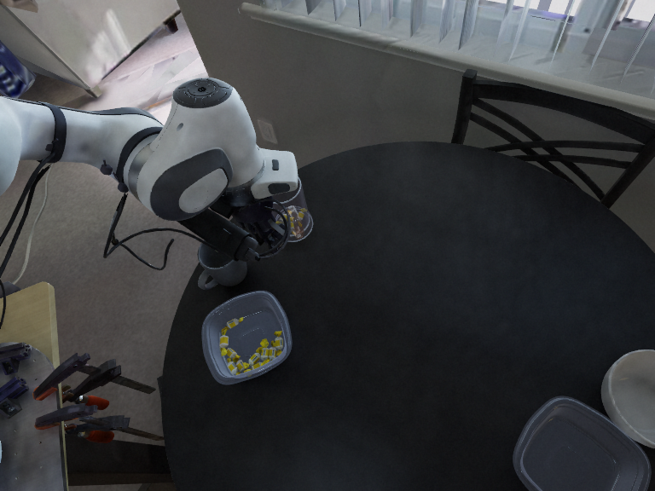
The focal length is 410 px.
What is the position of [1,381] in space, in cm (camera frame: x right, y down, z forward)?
(-61.4, 25.6, 77.9)

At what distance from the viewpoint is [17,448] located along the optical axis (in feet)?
2.341

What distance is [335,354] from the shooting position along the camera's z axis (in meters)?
0.839

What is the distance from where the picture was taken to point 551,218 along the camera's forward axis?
94.3 centimetres

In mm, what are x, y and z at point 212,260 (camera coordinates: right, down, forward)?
(-259, 34, 936)

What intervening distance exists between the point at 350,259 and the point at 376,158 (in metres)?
0.309

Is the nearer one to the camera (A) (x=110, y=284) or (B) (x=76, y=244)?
(A) (x=110, y=284)

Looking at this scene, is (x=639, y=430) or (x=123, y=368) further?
(x=123, y=368)

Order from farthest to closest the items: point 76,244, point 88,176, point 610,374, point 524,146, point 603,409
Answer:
point 88,176 → point 76,244 → point 524,146 → point 603,409 → point 610,374

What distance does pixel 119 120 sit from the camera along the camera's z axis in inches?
20.45

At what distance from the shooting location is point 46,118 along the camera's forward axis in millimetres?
445

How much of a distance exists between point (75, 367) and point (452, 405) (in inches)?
27.53

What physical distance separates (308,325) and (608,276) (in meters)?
0.633

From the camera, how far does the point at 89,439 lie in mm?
822

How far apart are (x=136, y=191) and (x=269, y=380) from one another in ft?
1.584

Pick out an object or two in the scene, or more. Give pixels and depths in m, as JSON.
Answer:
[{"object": "chair", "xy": [558, 103], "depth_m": 1.004}, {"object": "clear plastic container", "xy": [263, 307], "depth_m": 0.899}]

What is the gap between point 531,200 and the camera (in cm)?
97.2

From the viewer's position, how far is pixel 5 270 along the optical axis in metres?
1.964
